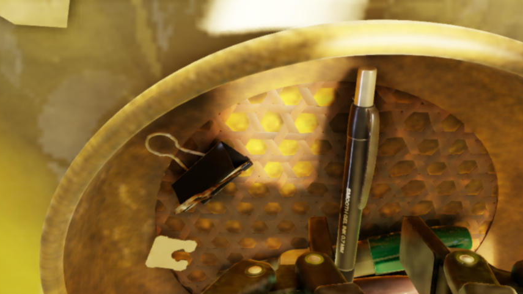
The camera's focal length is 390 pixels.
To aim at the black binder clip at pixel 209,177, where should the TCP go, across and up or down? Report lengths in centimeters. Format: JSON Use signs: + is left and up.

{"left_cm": 6.6, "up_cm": 2.3}

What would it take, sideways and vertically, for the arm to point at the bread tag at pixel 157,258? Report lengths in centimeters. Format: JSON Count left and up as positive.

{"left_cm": 10.2, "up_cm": -3.0}

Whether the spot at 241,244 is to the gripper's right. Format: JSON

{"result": false}

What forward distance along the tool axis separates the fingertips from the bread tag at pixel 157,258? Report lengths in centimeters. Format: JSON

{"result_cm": 3.5}

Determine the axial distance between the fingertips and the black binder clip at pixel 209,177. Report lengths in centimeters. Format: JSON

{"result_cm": 0.8}

